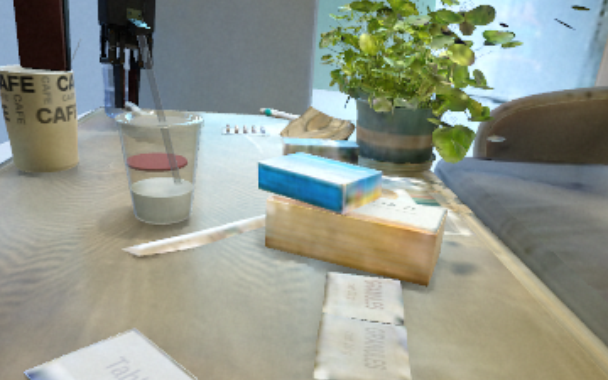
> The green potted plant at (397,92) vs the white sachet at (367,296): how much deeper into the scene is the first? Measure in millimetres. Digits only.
330
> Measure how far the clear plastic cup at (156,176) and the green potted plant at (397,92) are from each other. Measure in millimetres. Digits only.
391
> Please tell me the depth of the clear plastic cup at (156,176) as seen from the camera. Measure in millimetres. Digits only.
506
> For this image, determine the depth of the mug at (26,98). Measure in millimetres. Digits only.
625
